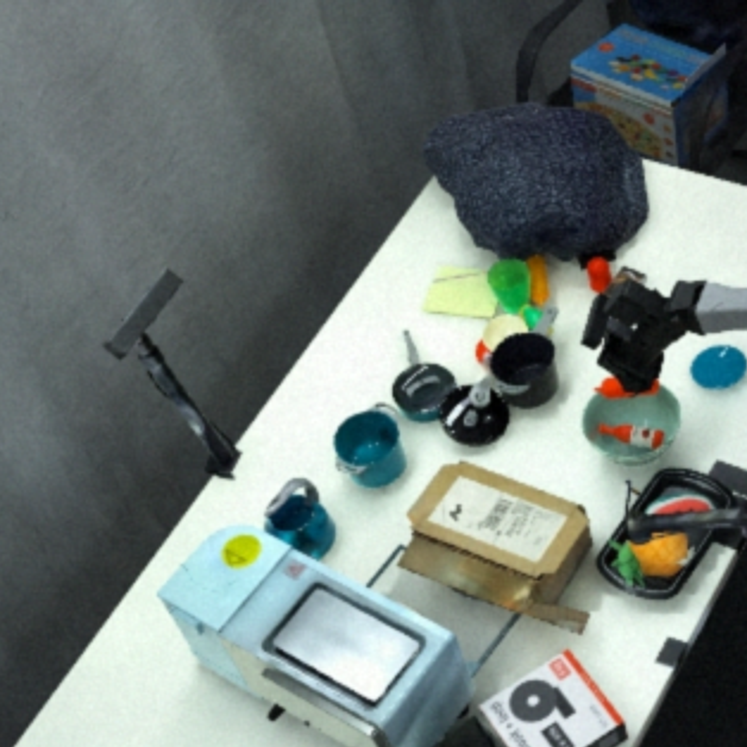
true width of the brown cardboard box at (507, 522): 0.29 m
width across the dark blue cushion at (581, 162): 0.36 m
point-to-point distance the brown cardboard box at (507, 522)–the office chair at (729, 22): 1.71 m
